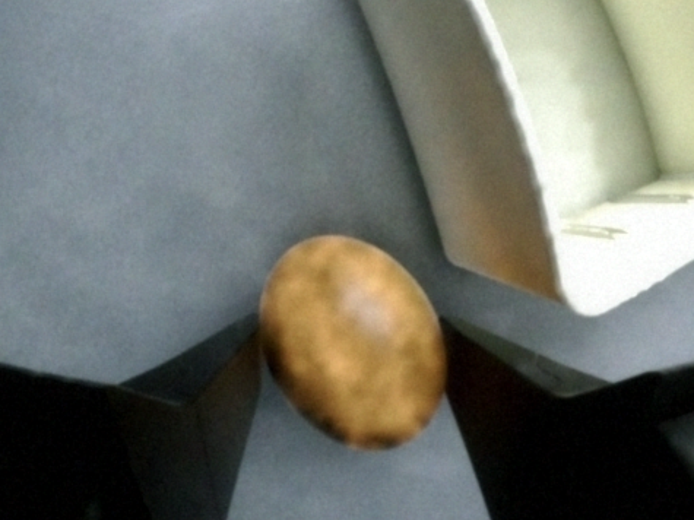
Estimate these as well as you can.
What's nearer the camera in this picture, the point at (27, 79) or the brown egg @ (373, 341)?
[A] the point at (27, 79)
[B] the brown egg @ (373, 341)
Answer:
B
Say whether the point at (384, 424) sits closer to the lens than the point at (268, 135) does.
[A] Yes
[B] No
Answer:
A
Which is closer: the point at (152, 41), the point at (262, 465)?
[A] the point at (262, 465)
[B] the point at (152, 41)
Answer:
B
